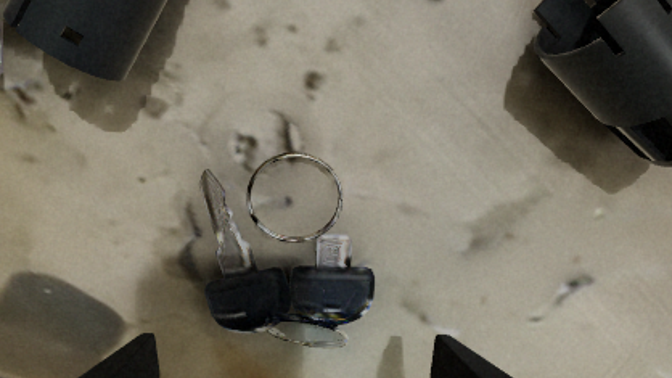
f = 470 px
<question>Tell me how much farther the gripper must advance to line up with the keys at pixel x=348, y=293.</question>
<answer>I'd say 2.0 cm.</answer>
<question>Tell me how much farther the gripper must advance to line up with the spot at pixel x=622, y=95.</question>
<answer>I'd say 0.5 cm.</answer>
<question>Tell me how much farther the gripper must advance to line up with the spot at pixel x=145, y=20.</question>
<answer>I'd say 0.9 cm.</answer>
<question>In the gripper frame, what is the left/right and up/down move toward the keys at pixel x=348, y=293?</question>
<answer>That's 1.5 cm right and 0.3 cm up.</answer>
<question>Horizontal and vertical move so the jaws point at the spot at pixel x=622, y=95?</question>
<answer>Adjust 6.4 cm right and 6.0 cm up.</answer>
